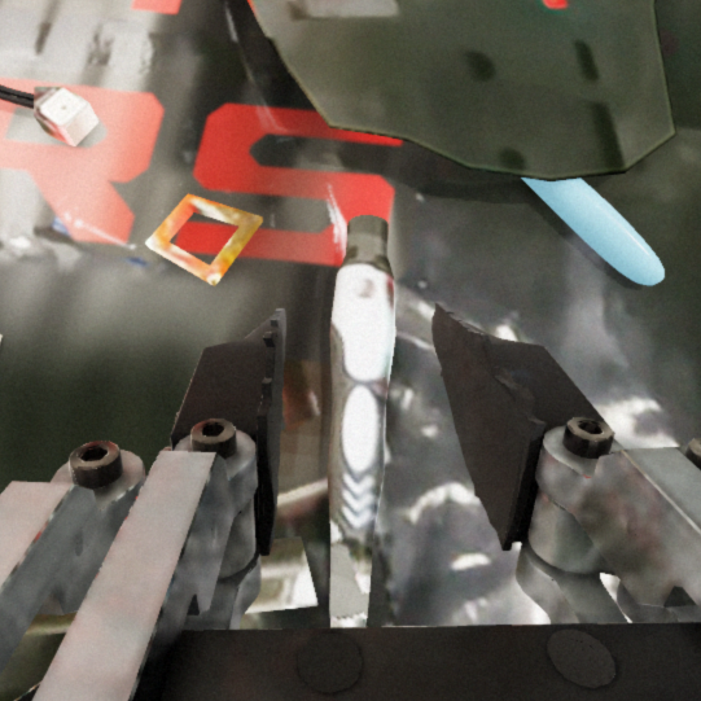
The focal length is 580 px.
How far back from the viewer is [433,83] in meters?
0.157

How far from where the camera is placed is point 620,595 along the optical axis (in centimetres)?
7.9

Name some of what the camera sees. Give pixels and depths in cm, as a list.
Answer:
- black cable (62, 122): 15.8 cm
- light blue handle (638, 262): 15.5 cm

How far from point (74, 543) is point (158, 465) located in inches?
0.39

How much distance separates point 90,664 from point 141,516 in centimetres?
1.4

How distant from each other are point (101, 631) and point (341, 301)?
4.34 inches

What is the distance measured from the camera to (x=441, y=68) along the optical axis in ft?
0.522

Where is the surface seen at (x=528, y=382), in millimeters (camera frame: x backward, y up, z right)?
(-88, -5, 27)

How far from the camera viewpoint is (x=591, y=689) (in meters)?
0.043

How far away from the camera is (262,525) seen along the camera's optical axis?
7.8 cm

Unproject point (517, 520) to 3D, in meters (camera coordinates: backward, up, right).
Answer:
(-0.081, -0.024, 0.023)

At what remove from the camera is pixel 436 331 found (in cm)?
12.8

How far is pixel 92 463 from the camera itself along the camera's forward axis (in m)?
0.061

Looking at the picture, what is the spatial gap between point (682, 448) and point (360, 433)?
0.241 ft

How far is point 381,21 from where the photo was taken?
16.1 centimetres
